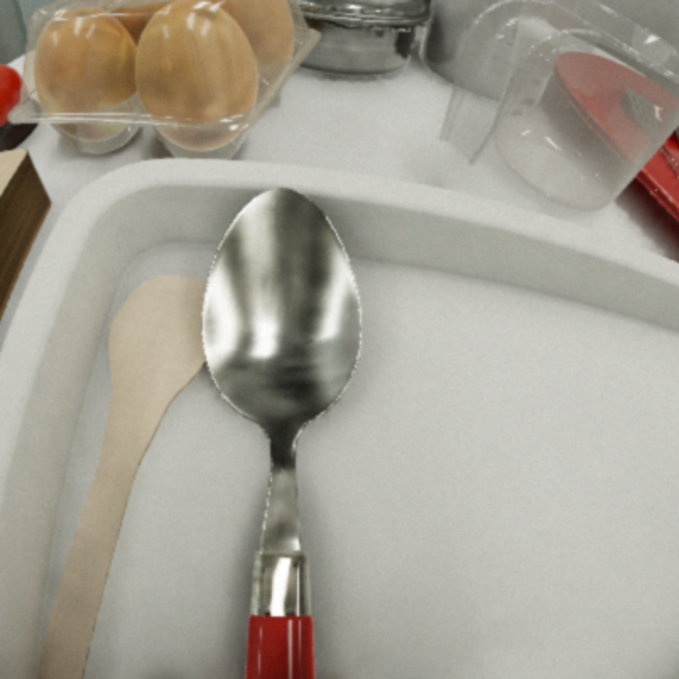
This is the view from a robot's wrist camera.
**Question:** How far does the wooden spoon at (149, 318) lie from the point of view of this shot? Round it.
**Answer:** 12 centimetres

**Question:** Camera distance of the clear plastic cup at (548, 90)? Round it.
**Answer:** 14 centimetres

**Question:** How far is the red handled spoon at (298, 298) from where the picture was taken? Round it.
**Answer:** 12 centimetres

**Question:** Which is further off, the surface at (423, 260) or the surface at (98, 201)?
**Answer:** the surface at (423, 260)

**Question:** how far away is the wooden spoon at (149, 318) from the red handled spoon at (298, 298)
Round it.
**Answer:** 4 centimetres

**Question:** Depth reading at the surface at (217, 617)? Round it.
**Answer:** 9 centimetres

